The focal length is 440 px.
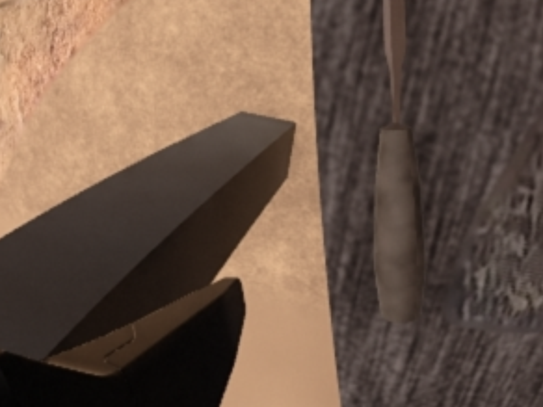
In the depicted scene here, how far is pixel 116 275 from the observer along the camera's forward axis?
14.08 inches

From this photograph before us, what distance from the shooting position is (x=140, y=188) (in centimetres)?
53.5

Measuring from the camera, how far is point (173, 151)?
691 millimetres

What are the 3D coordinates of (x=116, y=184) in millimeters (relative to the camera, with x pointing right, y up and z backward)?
(-196, 20, -534)

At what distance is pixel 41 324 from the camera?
0.284 m

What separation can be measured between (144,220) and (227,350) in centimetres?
38.1

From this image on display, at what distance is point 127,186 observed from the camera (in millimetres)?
534

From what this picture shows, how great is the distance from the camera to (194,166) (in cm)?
64.0

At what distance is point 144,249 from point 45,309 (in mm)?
122

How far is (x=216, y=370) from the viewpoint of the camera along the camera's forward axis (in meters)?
0.094

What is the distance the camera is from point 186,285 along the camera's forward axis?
0.519 meters

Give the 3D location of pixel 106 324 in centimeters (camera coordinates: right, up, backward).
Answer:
(-13.7, -9.7, -33.8)

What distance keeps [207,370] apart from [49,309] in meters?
0.266

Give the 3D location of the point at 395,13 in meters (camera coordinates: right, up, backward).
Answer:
(0.042, 0.069, -0.145)

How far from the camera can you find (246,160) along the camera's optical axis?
2.298ft

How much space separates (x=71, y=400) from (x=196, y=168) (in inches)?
23.27
